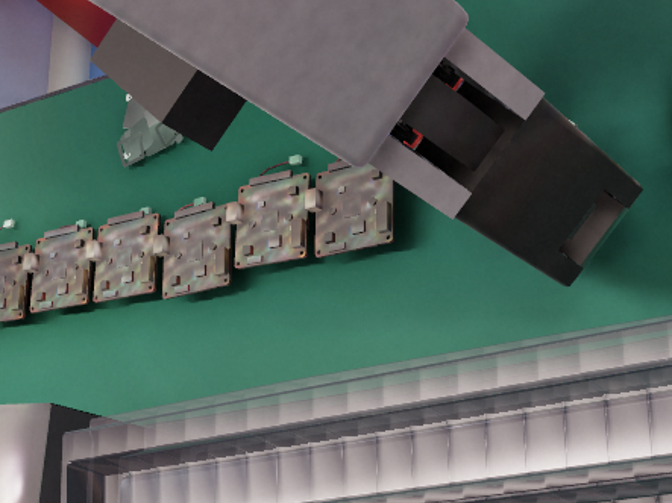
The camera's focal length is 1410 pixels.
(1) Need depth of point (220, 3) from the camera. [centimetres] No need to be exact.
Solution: ~29 centimeters
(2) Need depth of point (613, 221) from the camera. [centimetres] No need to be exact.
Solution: ~47 centimeters
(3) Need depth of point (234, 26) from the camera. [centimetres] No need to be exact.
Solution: ~29 centimeters
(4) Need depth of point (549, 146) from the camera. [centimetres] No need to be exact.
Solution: ~40 centimeters
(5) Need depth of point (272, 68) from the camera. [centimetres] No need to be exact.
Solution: ~31 centimeters
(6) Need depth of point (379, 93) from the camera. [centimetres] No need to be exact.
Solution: ~33 centimeters
